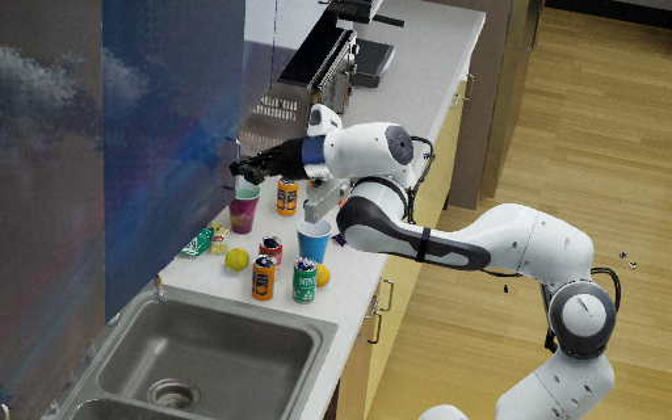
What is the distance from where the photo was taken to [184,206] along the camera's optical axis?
2249 millimetres

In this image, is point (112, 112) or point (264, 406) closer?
point (112, 112)

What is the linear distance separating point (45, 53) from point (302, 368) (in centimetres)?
145.1

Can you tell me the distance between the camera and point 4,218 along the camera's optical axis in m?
1.629

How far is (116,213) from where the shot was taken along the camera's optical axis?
201.9 cm

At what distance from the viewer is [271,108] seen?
3584 millimetres

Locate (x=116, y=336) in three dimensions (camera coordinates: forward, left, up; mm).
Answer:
(2987, 502, -289)

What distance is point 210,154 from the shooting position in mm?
2288

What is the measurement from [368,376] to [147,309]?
35.11 inches

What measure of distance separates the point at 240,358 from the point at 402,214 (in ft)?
3.433

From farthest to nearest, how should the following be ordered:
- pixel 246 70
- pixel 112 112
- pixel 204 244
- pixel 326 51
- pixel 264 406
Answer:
pixel 326 51
pixel 204 244
pixel 264 406
pixel 246 70
pixel 112 112

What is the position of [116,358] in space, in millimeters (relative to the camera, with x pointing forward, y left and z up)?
(2961, 498, -337)

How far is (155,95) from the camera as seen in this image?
202.8 centimetres

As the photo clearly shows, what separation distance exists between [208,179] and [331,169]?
0.802 ft

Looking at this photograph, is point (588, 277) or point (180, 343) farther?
point (180, 343)

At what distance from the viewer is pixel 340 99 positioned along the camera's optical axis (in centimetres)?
383.1

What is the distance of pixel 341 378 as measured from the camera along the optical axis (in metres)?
3.248
